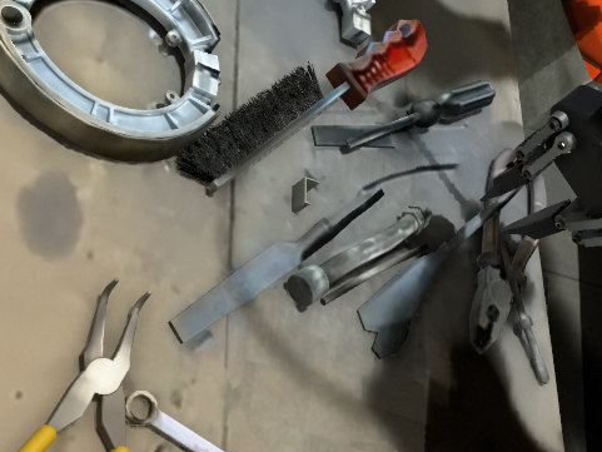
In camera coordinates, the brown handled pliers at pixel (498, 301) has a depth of 562 mm.
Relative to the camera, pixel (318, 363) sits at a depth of 469 mm.
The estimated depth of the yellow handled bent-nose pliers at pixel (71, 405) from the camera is 372 mm.
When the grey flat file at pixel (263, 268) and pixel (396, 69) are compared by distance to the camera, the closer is the grey flat file at pixel (263, 268).
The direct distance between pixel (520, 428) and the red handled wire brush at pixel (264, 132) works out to 262 mm.
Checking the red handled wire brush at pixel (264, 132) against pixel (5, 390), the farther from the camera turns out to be the red handled wire brush at pixel (264, 132).
